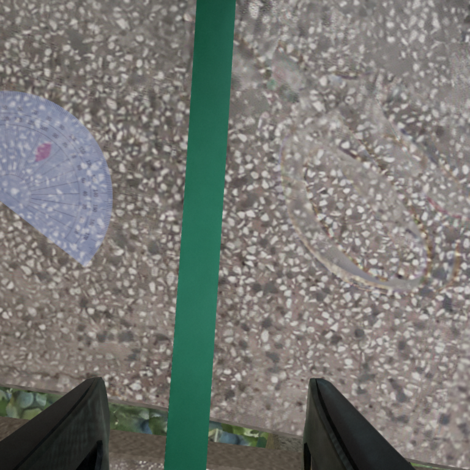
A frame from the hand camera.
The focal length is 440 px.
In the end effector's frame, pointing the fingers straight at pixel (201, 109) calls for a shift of 0.7cm to the left and 4.5cm up.
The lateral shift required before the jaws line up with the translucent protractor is 8.5cm to the left.
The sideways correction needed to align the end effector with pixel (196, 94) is 0.9cm to the left.
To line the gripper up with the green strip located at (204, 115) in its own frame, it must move 4.2cm up.
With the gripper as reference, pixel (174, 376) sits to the left.
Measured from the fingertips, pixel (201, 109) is 12.1cm away.
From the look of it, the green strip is 17.7cm from the camera.
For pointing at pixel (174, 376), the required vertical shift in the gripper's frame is down.
